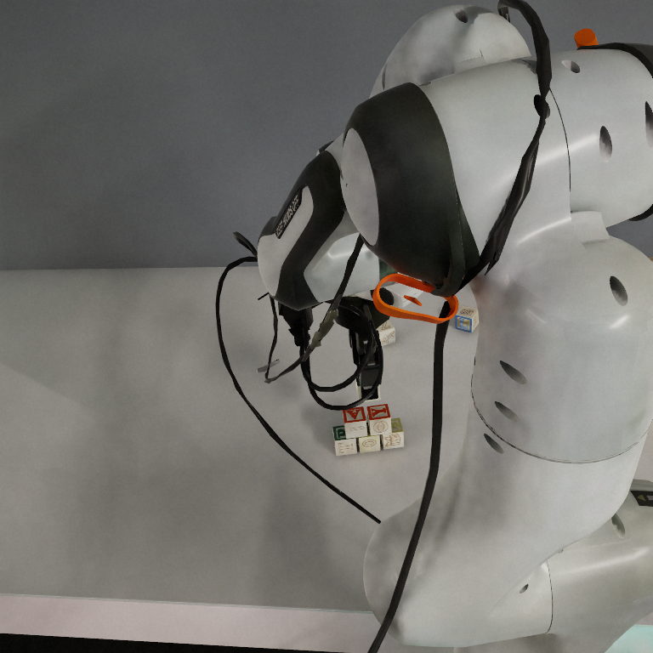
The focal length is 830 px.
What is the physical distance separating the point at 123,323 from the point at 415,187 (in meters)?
1.149

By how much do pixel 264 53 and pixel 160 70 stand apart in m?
0.184

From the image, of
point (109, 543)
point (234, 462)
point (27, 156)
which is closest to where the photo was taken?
point (109, 543)

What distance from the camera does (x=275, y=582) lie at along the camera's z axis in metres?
1.017

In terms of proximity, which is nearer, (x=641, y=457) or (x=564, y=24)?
(x=641, y=457)

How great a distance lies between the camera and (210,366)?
4.512 feet

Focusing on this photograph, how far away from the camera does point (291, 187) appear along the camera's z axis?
150.8 cm

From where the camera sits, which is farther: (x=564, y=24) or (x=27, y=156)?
(x=27, y=156)

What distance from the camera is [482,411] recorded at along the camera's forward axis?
501mm

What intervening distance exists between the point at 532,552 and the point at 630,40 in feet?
3.323

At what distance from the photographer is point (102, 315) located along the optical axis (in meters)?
1.527

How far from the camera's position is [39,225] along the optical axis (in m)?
1.621

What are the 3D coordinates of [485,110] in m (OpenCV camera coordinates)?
(0.084, -0.114, 0.437)

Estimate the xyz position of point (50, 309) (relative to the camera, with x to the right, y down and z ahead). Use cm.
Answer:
(-52.0, -3.3, 156.2)

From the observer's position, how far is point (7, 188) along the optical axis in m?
1.579

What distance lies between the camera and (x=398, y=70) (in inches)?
21.28

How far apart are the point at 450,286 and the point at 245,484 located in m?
0.758
